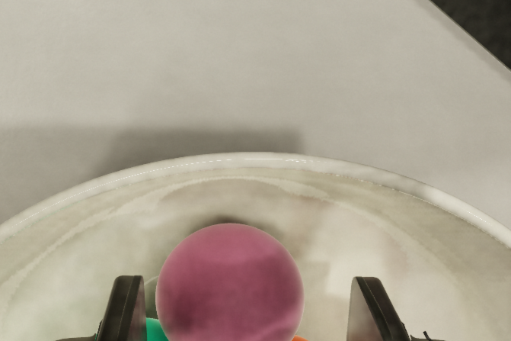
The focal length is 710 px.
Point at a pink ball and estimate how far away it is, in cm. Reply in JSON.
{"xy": [204, 300], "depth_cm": 17.0}
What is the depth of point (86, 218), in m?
0.175
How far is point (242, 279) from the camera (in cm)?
17.0
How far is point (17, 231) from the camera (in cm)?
13.4
